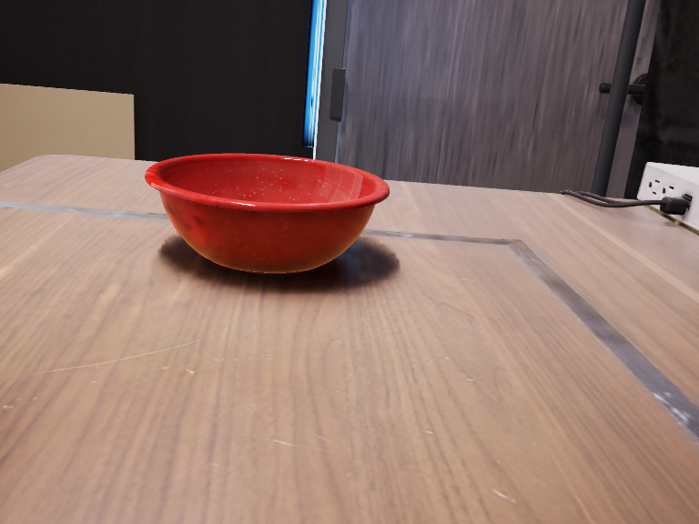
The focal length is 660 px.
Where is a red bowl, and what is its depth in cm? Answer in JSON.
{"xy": [312, 206], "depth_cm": 37.7}
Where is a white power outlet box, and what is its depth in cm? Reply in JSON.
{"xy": [670, 182], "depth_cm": 67.6}
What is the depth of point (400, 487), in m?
0.232
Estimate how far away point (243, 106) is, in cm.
182.4
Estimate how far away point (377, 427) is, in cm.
26.6
